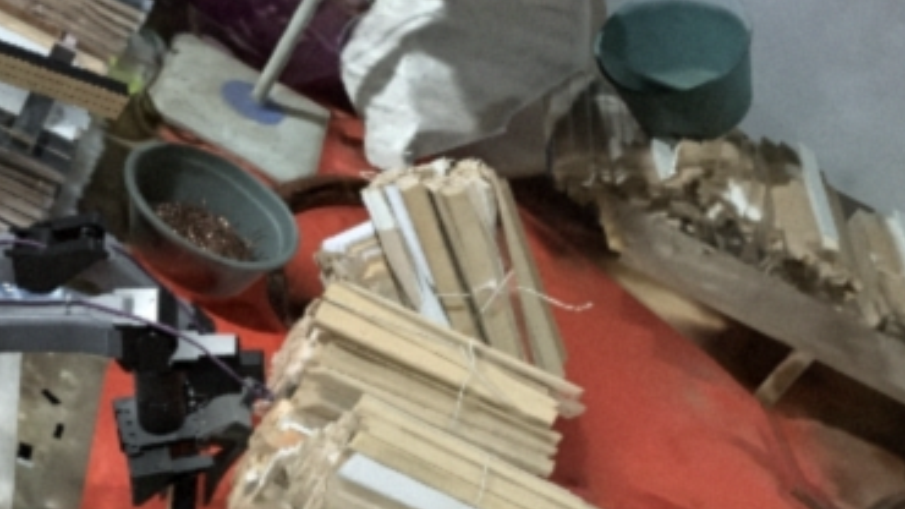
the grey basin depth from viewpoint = 327 centimetres.
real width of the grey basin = 29 centimetres.
